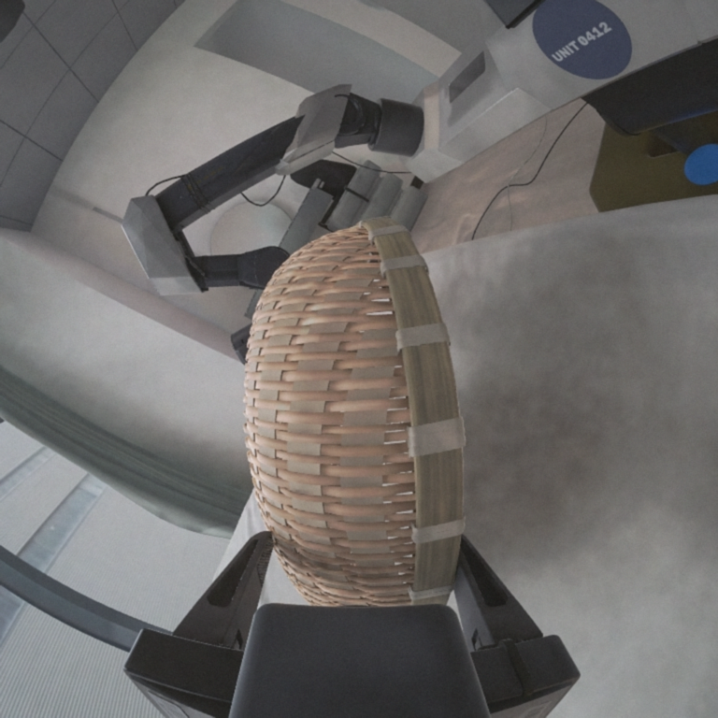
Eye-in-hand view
Query: Estimate the camera's range to the spot at x=425, y=134. Answer in a sentence.
Result: The z-distance from the camera to the spot at x=425, y=134 is 417 millimetres.
Query: Do you think the woven basket at x=322, y=289 or the spot at x=482, y=325 is closer to the camera? Answer in a sentence.
Result: Between the spot at x=482, y=325 and the woven basket at x=322, y=289, the nearer to the camera turns out to be the woven basket at x=322, y=289.
Query: how much farther is the spot at x=526, y=283 compared to the spot at x=574, y=355
Answer in a sentence.
Result: In this image, the spot at x=526, y=283 is behind the spot at x=574, y=355 by roughly 93 millimetres.
Query: What's the as-the-crow-flies distance from the woven basket at x=322, y=289 to the spot at x=425, y=134? Answer in a sentence.
Result: The straight-line distance between the woven basket at x=322, y=289 and the spot at x=425, y=134 is 410 millimetres.
Query: The spot at x=529, y=161 vs the spot at x=376, y=227: how much deeper into the scene is the first? Answer in a sentence.
Result: From the viewpoint, the spot at x=529, y=161 is farther than the spot at x=376, y=227 by approximately 1057 millimetres.
Query: Guess how far the spot at x=603, y=657 is from the lens. Answer in a sentence.
Result: Measured from the camera, the spot at x=603, y=657 is 111 millimetres away.
